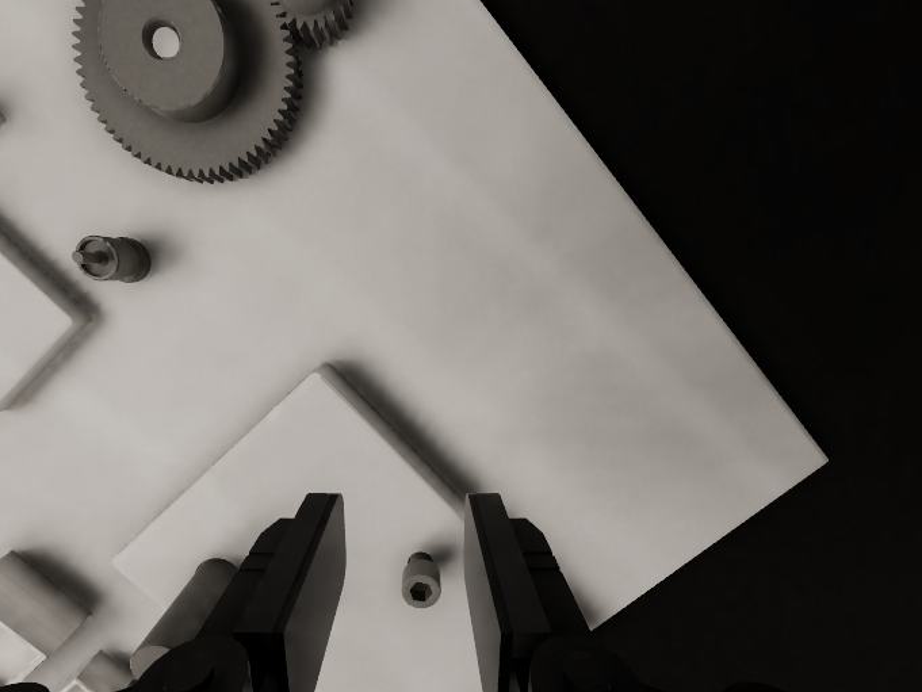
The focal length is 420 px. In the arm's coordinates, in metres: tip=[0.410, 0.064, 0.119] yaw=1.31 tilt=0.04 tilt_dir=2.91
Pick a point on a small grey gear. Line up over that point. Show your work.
Small grey gear: pixel (324, 20)
Spot straight below the gripper: (412, 430)
Offset right in the image ≈ -0.023 m
Offset up in the image ≈ 0.125 m
Image right, in the arm's axes = (cos(yaw), sin(yaw)) = (cos(1.31), sin(1.31)) = (0.258, 0.966)
Image up, in the arm's axes = (-sin(yaw), cos(yaw)) = (-0.966, 0.258)
Move = offset right · image right + offset up · image up = -0.023 · (0.258, 0.966) + 0.125 · (-0.966, 0.258) = (-0.127, 0.010) m
Goal = tip + move = (0.410, 0.064) + (-0.127, 0.010) = (0.283, 0.074) m
Distance to move = √((-0.127)² + 0.010²) = 0.127 m
Lined up before the move (within 0.02 m)? 0.127 ≥ 0.02, so no
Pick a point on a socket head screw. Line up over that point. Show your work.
Socket head screw: pixel (421, 564)
Spot straight below the gripper: (412, 430)
Offset right in the image ≈ 0.004 m
Offset up in the image ≈ -0.038 m
Image right, in the arm's axes = (cos(yaw), sin(yaw)) = (cos(1.31), sin(1.31)) = (0.258, 0.966)
Image up, in the arm's axes = (-sin(yaw), cos(yaw)) = (-0.966, 0.258)
Move = offset right · image right + offset up · image up = 0.004 · (0.258, 0.966) + (-0.038) · (-0.966, 0.258) = (0.038, -0.006) m
Goal = tip + move = (0.410, 0.064) + (0.038, -0.006) = (0.448, 0.058) m
Distance to move = √(0.038² + (-0.006)²) = 0.038 m
Lined up before the move (within 0.02 m)? 0.038 ≥ 0.02, so no
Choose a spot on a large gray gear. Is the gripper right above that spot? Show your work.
Large gray gear: pixel (184, 109)
Spot straight below the gripper: (412, 430)
Offset right in the image ≈ -0.061 m
Offset up in the image ≈ 0.100 m
Image right, in the arm's axes = (cos(yaw), sin(yaw)) = (cos(1.31), sin(1.31)) = (0.258, 0.966)
Image up, in the arm's axes = (-sin(yaw), cos(yaw)) = (-0.966, 0.258)
Move = offset right · image right + offset up · image up = -0.061 · (0.258, 0.966) + 0.100 · (-0.966, 0.258) = (-0.112, -0.033) m
Goal = tip + move = (0.410, 0.064) + (-0.112, -0.033) = (0.298, 0.031) m
Distance to move = √((-0.112)² + (-0.033)²) = 0.117 m
Lined up (within 0.02 m)? 0.117 ≥ 0.02, so no
